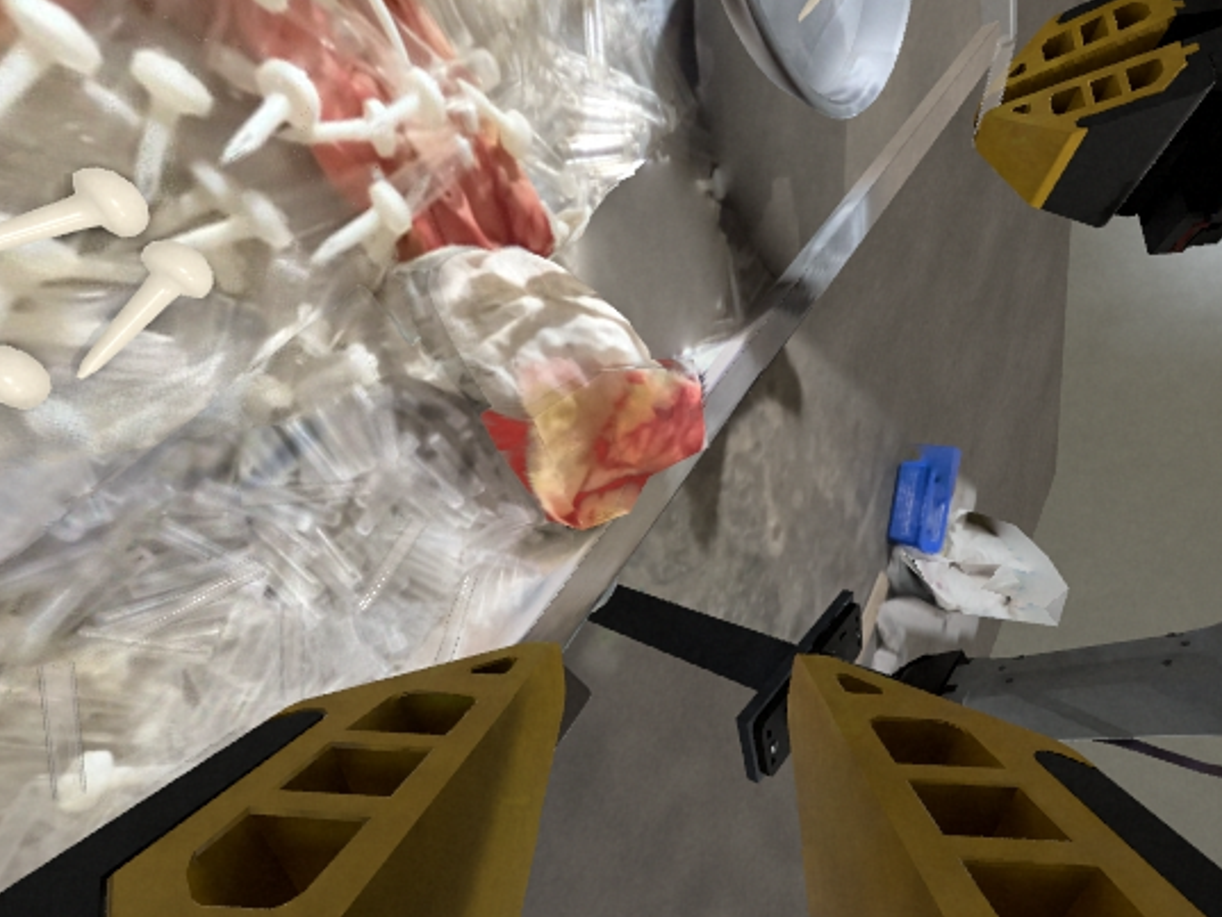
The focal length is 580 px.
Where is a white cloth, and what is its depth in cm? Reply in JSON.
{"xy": [545, 347], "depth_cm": 25.8}
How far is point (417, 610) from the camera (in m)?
0.254
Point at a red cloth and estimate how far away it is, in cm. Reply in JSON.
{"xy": [472, 187], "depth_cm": 23.5}
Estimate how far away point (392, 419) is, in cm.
23.5
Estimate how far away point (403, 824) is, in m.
0.049
